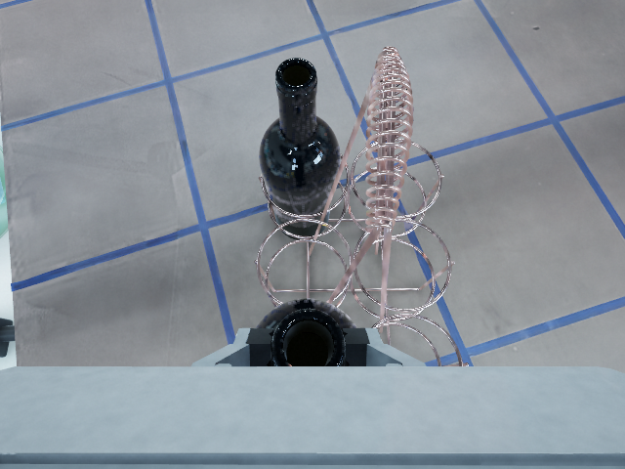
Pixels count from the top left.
I'd like the distance from the camera to the copper wire rack located at 388,99. -> The depth at the copper wire rack located at 388,99 is 0.168 meters.
Find the depth of the point at 537,408. -> The camera is separated from the point at 537,408 by 0.104 meters.
Of the two, the point at 427,436 and the point at 61,269, which is closest to the camera? -> Checking the point at 427,436 against the point at 61,269, the one with less depth is the point at 427,436.
I'd like the distance from the camera to the point at 488,446. -> From the viewpoint of this photo, the point at 488,446 is 0.091 meters away.
Where along the depth axis is the point at 163,433, counting from the camera? -> From the lens, the point at 163,433 is about 0.094 meters away.
what is distance of the point at 434,409 to the camera -> The estimated depth of the point at 434,409 from the camera is 0.103 meters.
